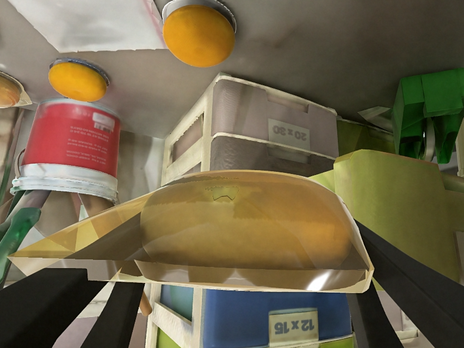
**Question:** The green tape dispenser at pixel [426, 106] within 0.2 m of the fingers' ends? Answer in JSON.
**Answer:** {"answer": false}

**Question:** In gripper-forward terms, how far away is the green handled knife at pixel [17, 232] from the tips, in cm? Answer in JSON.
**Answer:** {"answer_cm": 19.8}

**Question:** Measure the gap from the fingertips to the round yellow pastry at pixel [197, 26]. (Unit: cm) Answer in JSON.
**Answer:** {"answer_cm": 27.8}

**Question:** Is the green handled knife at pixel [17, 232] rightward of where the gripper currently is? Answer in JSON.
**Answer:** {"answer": false}

